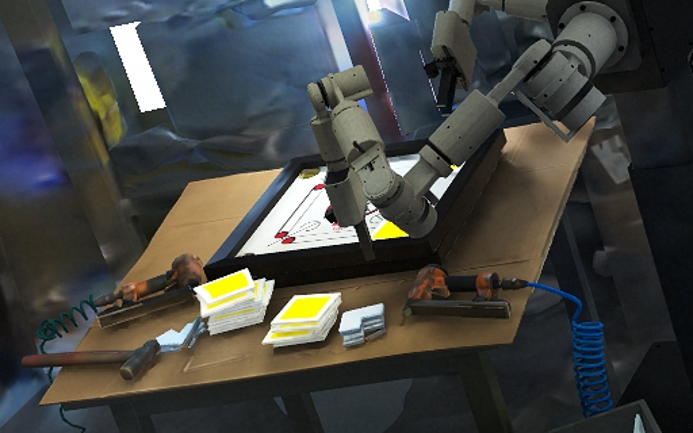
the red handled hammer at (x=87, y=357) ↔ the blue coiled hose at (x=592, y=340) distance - 3.2ft
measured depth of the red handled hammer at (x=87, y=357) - 14.1ft
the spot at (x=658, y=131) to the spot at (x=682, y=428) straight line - 2.2ft
